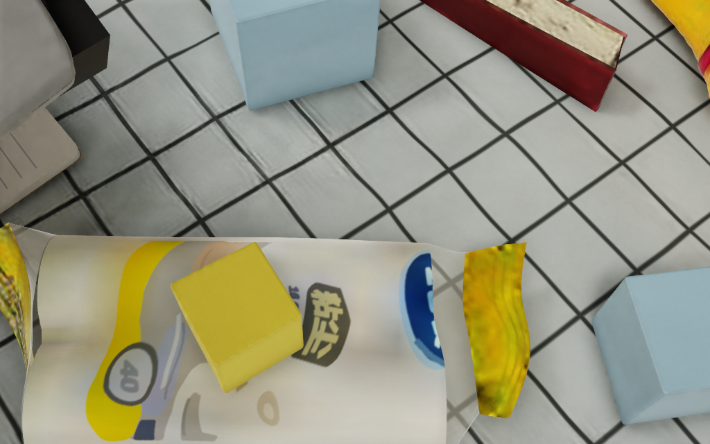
How far from the camera would you say the yellow block at <241, 318> is? In cm, please. Tell me briefly.
Somewhere near 29.1 centimetres.
Tell me how far into the scene pixel <224, 347> sits, measured from the camera. In cm, please. Tell me briefly.
28.6 centimetres, roughly.
How far is pixel <231, 118> from me, looking through this camera? In cm, please. Tell me briefly.
Approximately 42.8 centimetres.
What is the distance between the camera and pixel <403, 289>? In cm, please. Tell me briefly.
I'd estimate 33.7 centimetres.
between pixel <401, 86> and pixel <386, 432> which is further from camera
Tell me briefly.
Pixel <401, 86>, I'd say.
Depth to pixel <388, 351>, please. In cm, please. Tell me briefly.
Depth: 32.6 centimetres.
